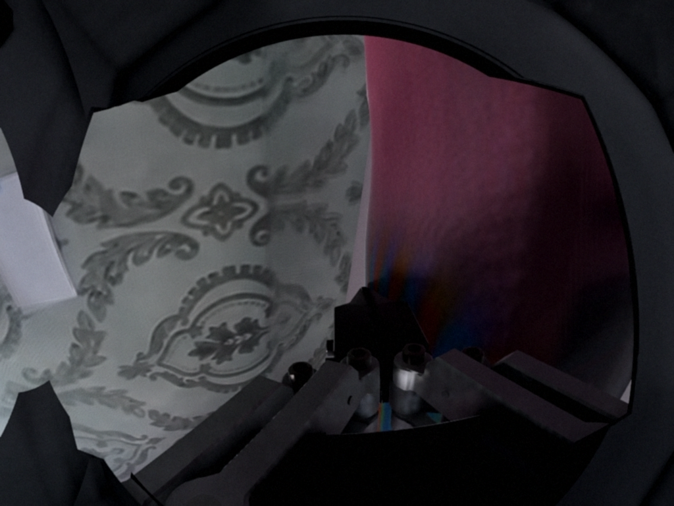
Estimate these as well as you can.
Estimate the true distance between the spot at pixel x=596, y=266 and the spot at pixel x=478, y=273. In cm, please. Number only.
3.7
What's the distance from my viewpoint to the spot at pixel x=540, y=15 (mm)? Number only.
13
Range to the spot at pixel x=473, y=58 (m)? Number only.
0.013
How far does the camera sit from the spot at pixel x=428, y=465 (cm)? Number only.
3.3
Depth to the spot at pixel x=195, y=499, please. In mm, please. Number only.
23
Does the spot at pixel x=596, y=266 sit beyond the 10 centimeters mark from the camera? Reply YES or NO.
NO
